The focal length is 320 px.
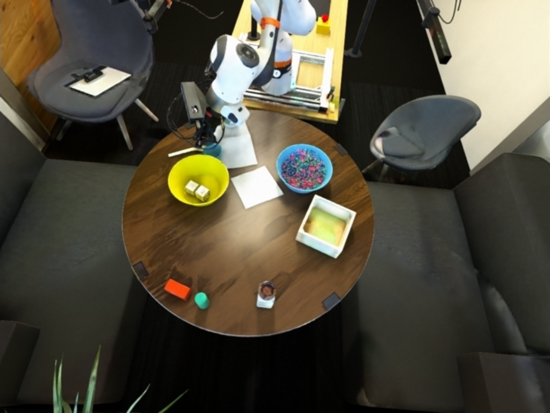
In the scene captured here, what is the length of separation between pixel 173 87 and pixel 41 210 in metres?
1.474

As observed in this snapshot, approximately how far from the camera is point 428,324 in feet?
4.890

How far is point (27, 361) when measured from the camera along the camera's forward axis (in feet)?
4.211

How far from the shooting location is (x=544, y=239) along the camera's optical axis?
136.9cm

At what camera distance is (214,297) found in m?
0.846

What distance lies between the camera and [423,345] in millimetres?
1442

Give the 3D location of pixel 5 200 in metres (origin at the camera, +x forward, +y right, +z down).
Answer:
(1.528, -1.296, -0.027)

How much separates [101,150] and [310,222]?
1.932m

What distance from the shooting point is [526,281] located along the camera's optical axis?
1374 millimetres

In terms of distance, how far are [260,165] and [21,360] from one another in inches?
47.97

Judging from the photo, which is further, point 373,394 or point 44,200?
point 44,200

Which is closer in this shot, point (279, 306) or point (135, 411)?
point (279, 306)

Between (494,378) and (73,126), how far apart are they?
2.893 metres

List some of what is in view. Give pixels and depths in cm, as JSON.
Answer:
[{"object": "cream wooden box", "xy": [315, 229], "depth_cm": 95.5}, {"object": "yellow bowl", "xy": [204, 168], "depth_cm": 100.1}, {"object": "white clipboard", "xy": [109, 76], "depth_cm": 197.0}, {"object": "chair", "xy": [443, 118], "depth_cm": 173.3}, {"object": "white napkin", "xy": [248, 190], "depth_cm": 100.4}]

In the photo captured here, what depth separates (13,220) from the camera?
1576 millimetres

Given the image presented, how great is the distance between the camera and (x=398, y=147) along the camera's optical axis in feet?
6.244

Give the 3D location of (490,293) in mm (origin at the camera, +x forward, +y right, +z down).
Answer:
(1535, 1040, 419)

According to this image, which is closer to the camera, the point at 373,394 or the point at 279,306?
the point at 279,306
